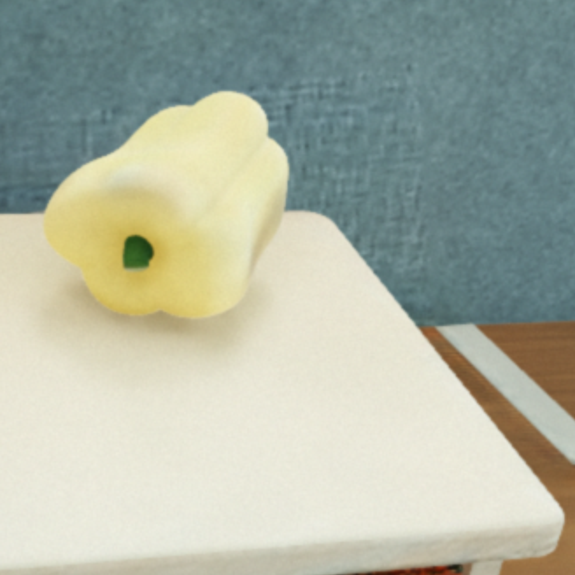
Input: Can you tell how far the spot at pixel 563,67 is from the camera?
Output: 670mm or so.
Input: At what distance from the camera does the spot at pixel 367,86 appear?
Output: I'd estimate 644mm.
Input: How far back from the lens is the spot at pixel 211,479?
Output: 403mm from the camera.
